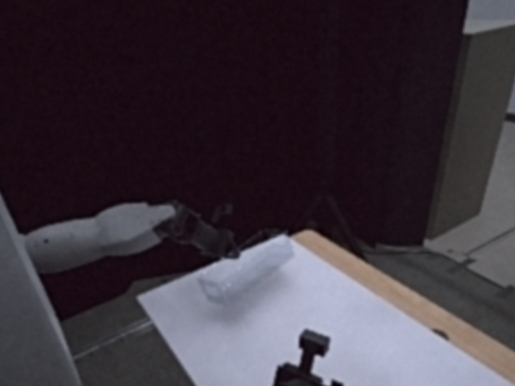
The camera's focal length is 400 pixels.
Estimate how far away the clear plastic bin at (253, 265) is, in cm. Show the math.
Physical size: about 26.3 cm
Edges: (205, 298), (289, 238)
Size in pixels = sqrt((289 - 205)^2 + (298 - 238)^2) = 103 px
Distance from the camera = focal length * physical size / size in pixels = 400 * 26.3 / 103 = 102.1 cm
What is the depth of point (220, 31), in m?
1.748
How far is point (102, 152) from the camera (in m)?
1.878
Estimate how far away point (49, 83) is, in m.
1.579
